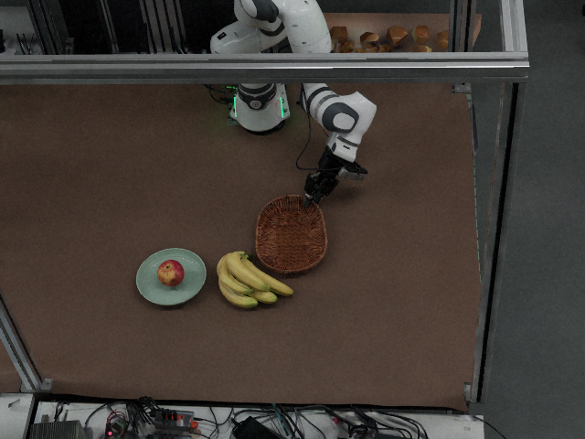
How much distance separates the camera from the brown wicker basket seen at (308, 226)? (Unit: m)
3.30 metres
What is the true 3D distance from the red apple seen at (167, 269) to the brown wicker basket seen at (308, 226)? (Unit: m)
0.44 metres
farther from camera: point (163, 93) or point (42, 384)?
point (163, 93)
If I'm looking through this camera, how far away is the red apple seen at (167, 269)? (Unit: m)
3.15 metres
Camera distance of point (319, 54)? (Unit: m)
2.06 metres
